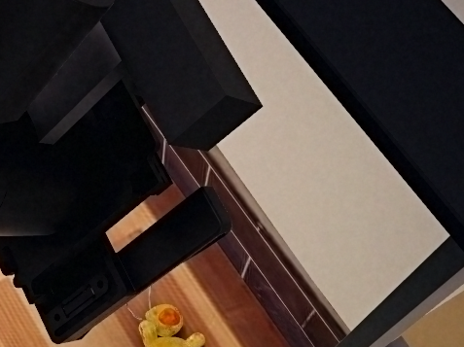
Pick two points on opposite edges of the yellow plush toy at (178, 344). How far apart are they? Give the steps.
Real span ≈ 4.7 cm
Edge pixels: (144, 342), (201, 346)
Span in pixels = √((201 - 144)² + (346 - 342)²) = 57 px
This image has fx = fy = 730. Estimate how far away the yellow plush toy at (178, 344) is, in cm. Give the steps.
Distance from the camera = focal length × real span / span in pixels = 730 × 4.7 / 57 = 60.2 cm
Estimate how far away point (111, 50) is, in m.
0.25
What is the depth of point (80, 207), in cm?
29.5
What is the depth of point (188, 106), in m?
0.23
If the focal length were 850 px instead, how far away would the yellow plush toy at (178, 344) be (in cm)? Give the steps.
Distance from the camera = focal length × real span / span in pixels = 850 × 4.7 / 57 = 70.1 cm
